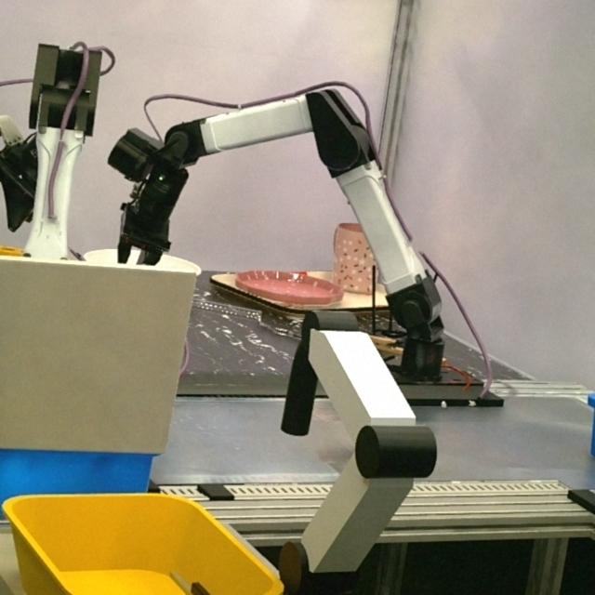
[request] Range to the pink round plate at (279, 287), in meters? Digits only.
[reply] 3.30
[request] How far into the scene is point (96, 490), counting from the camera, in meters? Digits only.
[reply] 1.98
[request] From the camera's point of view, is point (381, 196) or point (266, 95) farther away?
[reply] point (266, 95)
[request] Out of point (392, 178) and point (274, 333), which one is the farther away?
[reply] point (392, 178)
